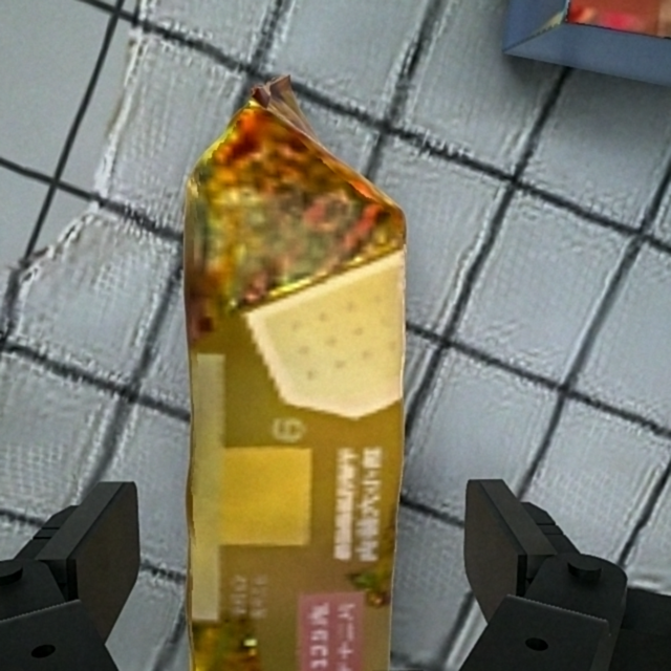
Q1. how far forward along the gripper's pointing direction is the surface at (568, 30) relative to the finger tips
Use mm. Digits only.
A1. 12

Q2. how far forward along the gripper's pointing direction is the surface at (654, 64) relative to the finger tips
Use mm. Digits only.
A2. 29

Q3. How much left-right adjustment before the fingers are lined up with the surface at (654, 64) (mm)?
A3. right by 83

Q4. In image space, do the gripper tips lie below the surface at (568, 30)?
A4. yes

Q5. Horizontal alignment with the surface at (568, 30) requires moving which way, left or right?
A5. right

